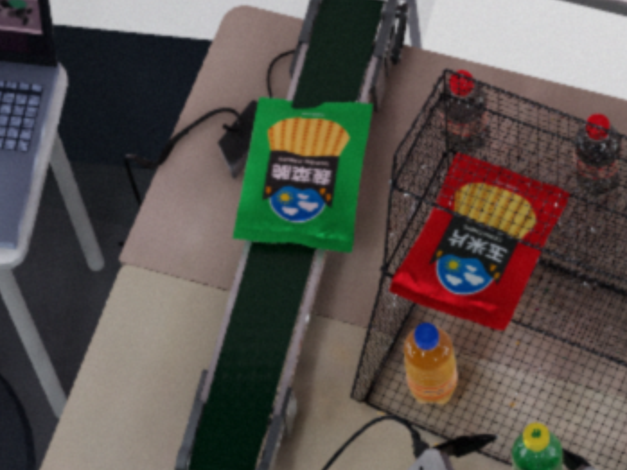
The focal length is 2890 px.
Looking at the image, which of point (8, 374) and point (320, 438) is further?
point (8, 374)

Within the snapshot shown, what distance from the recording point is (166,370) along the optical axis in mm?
3632

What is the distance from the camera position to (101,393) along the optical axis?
11.894ft

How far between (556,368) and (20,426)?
1151mm

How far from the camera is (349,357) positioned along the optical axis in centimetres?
361.6

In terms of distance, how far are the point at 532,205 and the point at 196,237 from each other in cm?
50.1

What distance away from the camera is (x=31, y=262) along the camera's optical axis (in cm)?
459.3

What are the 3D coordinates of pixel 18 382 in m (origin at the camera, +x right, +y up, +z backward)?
(-0.458, -0.230, -4.501)

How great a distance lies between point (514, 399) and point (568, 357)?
0.088 meters

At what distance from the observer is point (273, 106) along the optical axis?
369.9cm

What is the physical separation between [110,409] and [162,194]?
30.6 centimetres

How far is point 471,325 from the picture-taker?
362.0 centimetres

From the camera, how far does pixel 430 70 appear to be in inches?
149.21

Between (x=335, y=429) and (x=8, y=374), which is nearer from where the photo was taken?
(x=335, y=429)

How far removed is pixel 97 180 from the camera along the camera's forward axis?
4650 mm

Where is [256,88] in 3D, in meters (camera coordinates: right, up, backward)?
(-0.075, 0.192, -3.802)
